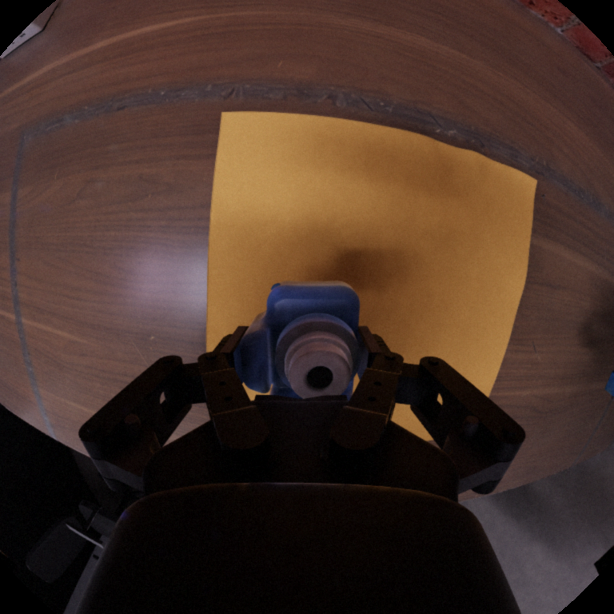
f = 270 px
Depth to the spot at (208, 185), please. 19.4 centimetres or so.
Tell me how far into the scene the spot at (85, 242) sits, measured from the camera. Close to 20.2 centimetres.
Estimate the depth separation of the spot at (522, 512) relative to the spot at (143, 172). My estimate is 37.1 centimetres.
